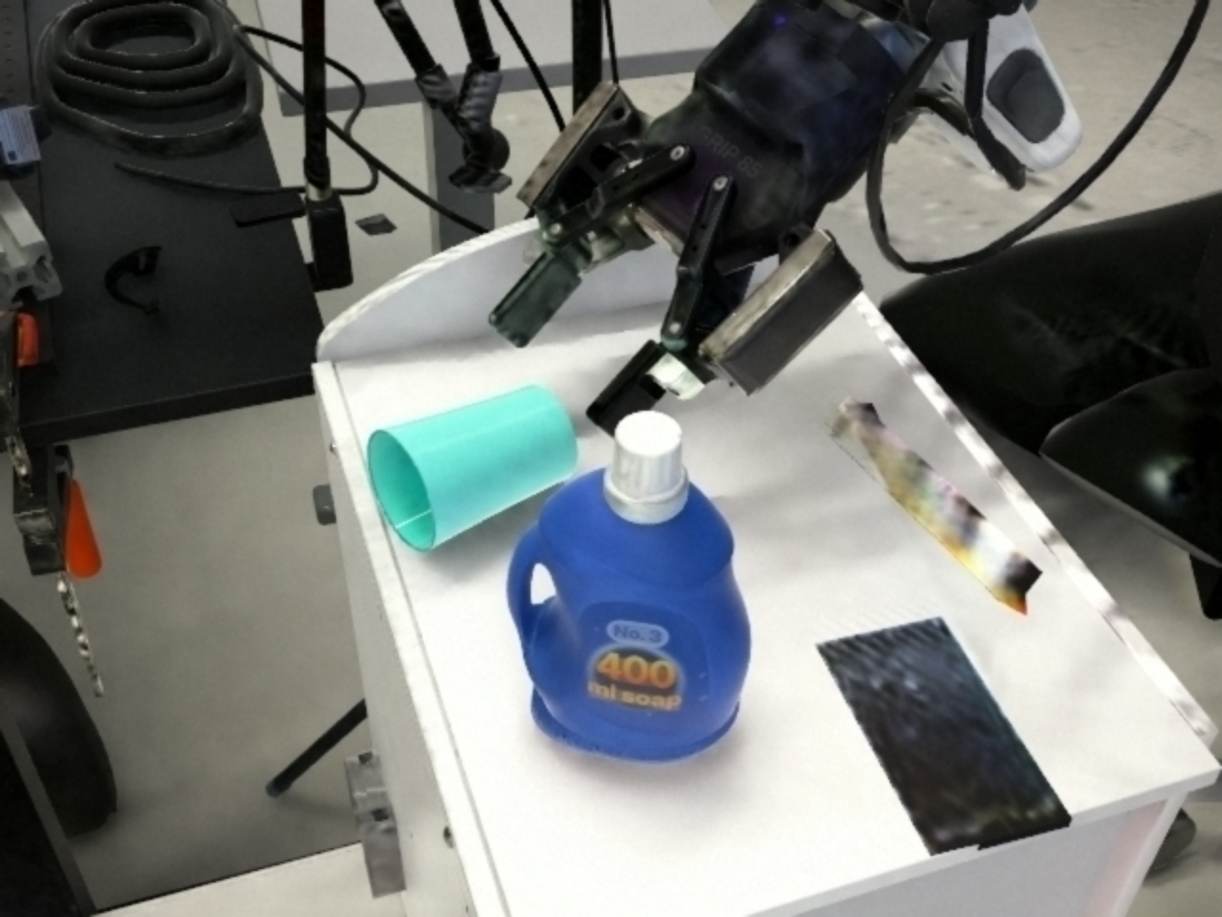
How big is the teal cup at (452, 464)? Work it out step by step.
Real size ≈ 8.1 cm
Opposite edges: (378, 502), (564, 408)
Size in pixels = √((564 − 378)² + (502 − 408)²) = 208 px
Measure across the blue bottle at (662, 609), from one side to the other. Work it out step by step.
Real size ≈ 7.5 cm
Opposite edges: (519, 638), (742, 594)
Size in pixels = √((742 − 519)² + (638 − 594)²) = 227 px
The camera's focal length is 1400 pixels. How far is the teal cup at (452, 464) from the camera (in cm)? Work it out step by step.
Distance = focal length × real size ÷ size in pixels = 1400 × 8.1 ÷ 208 = 54.5 cm
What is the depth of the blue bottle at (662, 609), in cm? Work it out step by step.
Distance = focal length × real size ÷ size in pixels = 1400 × 7.5 ÷ 227 = 46.3 cm
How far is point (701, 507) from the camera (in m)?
0.405
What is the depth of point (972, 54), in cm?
40.3
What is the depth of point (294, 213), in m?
0.930
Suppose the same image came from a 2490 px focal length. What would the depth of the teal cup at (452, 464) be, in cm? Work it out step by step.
Distance = focal length × real size ÷ size in pixels = 2490 × 8.1 ÷ 208 = 97.0 cm
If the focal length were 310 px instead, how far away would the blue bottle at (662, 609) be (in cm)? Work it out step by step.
Distance = focal length × real size ÷ size in pixels = 310 × 7.5 ÷ 227 = 10.2 cm
